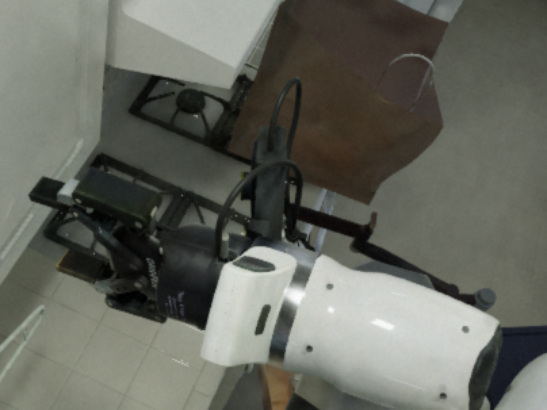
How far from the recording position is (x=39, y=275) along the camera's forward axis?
1329mm

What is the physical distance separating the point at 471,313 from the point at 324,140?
1.052 m

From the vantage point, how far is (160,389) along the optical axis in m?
1.265

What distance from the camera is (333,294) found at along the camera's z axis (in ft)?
1.480

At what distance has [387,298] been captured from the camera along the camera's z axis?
1.464 feet

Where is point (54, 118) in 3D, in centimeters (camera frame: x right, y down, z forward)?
(-25.2, -10.0, 76.2)

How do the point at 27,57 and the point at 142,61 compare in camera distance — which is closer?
the point at 27,57

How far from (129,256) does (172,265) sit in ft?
0.127

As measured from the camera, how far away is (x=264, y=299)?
429 mm

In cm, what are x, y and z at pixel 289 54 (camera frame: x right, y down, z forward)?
(2.7, -29.2, 135.6)

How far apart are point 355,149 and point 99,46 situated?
0.764 m

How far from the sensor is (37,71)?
66.1cm

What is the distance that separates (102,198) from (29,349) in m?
0.903

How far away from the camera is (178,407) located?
1.254m

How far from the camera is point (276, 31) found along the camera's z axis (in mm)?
1335
